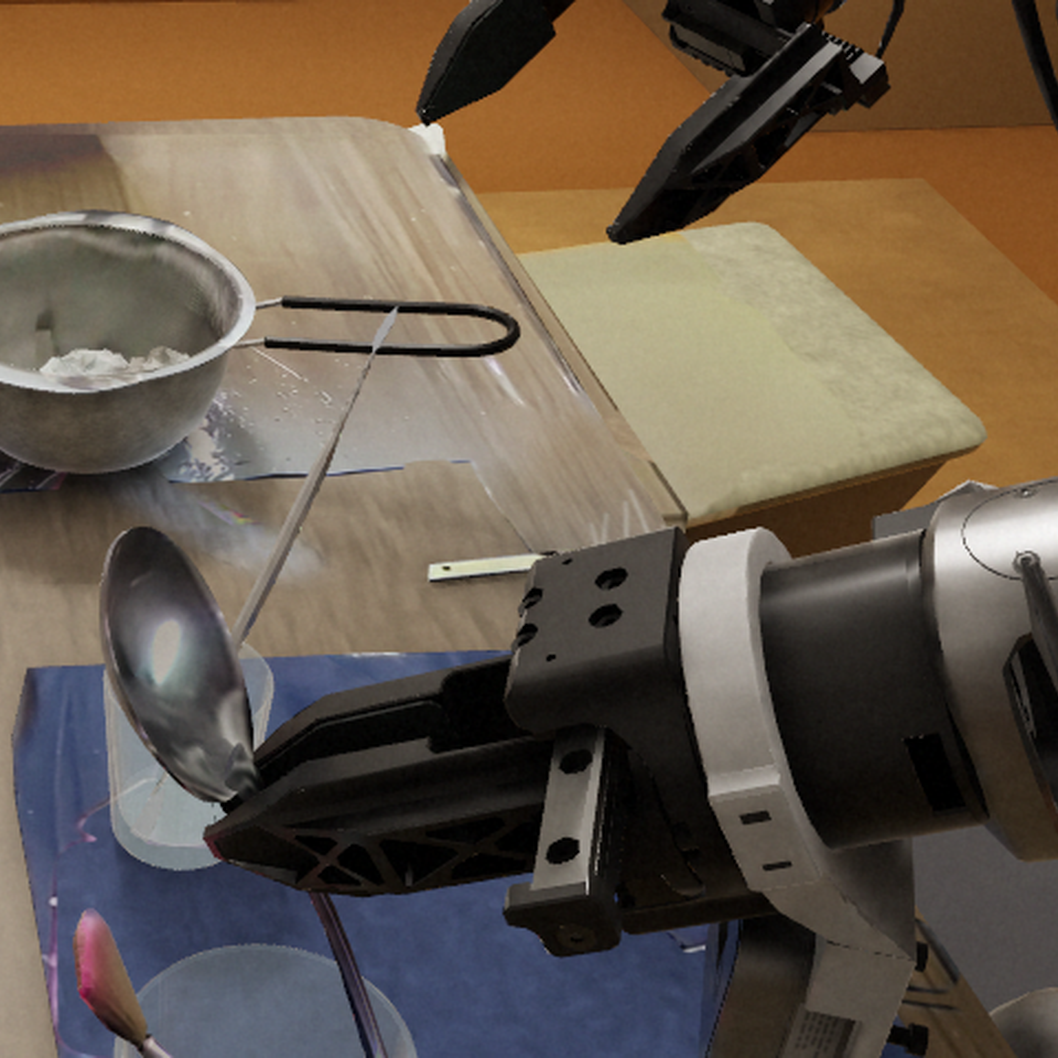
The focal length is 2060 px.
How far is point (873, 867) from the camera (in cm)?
35.4
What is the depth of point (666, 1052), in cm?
59.4
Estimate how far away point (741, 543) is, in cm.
34.1
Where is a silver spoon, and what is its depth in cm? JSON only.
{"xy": [181, 635], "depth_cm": 39.0}
